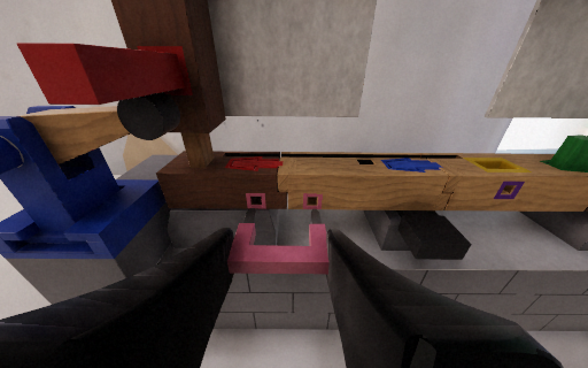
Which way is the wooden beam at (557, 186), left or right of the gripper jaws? Pretty sure it's right.
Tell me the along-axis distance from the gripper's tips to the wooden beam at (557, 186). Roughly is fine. About 3 centimeters.
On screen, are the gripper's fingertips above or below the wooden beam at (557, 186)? The gripper's fingertips appear below the wooden beam at (557, 186) in the image.
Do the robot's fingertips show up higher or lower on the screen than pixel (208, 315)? In the image, the robot's fingertips appear higher than pixel (208, 315).
